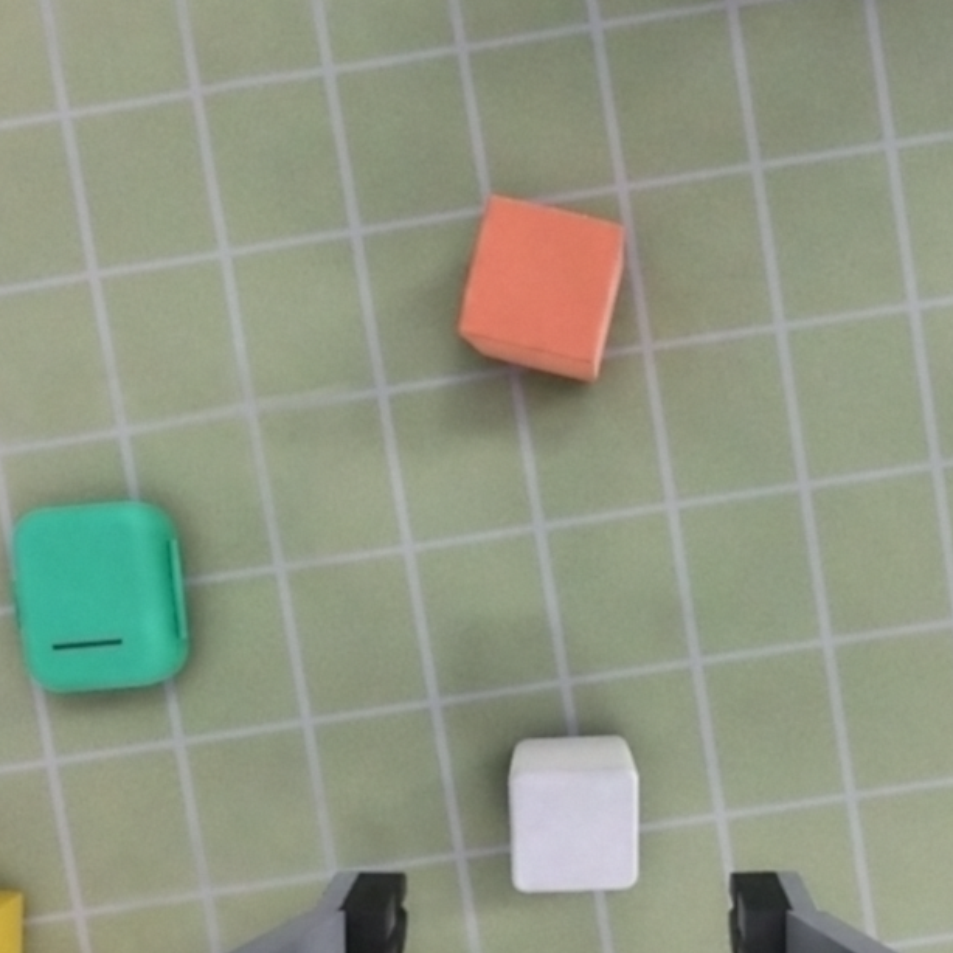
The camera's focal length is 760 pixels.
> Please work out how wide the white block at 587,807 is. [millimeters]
I'd say 33 mm.
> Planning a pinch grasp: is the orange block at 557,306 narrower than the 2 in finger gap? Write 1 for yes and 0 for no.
1
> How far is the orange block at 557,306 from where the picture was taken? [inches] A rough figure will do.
I'd estimate 7 in.
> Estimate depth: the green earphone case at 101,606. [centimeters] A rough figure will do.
Roughly 21 cm.
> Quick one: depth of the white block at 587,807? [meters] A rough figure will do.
Maybe 0.20 m.
